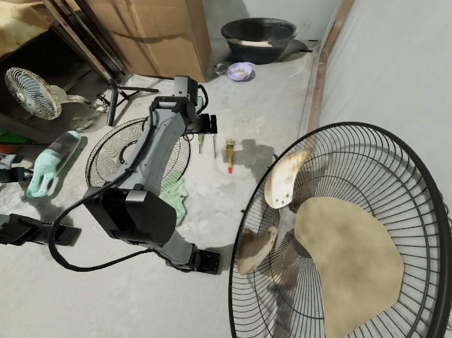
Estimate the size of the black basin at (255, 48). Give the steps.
Physical size ≈ 42.2 cm
Opposite edges: (227, 41), (289, 41)
Size in pixels = 289 - 227 = 62 px
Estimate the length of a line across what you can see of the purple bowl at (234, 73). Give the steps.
Physical size ≈ 16.7 cm
Opposite edges: (227, 72), (251, 72)
Size in pixels = 251 - 227 = 24 px
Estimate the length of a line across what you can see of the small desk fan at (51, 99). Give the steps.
Physical size ≈ 18.2 cm
Opposite edges: (43, 118), (58, 87)
Size in pixels = √((58 - 43)² + (118 - 87)²) = 34 px
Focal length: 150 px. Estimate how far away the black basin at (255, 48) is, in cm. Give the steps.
Distance = focal length · physical size / size in pixels = 150 · 42.2 / 62 = 102.1 cm
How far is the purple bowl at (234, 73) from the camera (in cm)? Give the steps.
Distance = focal length · physical size / size in pixels = 150 · 16.7 / 24 = 104.4 cm
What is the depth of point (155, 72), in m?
1.046
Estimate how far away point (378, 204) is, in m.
0.269
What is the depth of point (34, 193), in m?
0.660
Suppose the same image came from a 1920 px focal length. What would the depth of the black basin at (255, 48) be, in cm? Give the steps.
Distance = focal length · physical size / size in pixels = 1920 · 42.2 / 62 = 1306.8 cm
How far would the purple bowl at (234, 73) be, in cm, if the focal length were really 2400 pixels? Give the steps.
Distance = focal length · physical size / size in pixels = 2400 · 16.7 / 24 = 1670.0 cm
